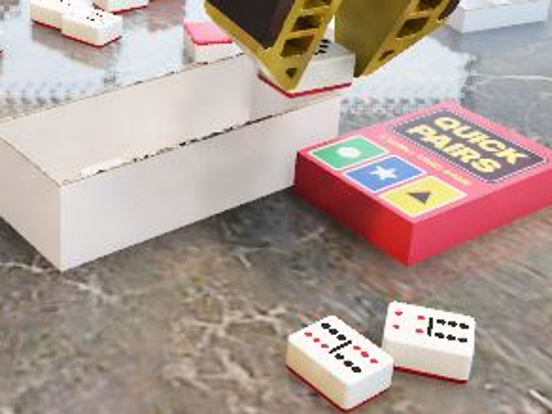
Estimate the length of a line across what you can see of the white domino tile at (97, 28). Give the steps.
Real size: about 3.6 cm
Opposite edges: (62, 17), (122, 37)
Size in pixels = sqrt((122 - 62)^2 + (37 - 17)^2) = 63 px
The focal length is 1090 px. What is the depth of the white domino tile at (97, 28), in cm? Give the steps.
Distance = focal length * real size / size in pixels = 1090 * 3.6 / 63 = 62.3 cm
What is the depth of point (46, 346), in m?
0.38
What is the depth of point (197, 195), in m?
0.44
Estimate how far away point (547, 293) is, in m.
0.41
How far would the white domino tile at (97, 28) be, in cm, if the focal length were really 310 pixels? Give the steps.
Distance = focal length * real size / size in pixels = 310 * 3.6 / 63 = 17.7 cm
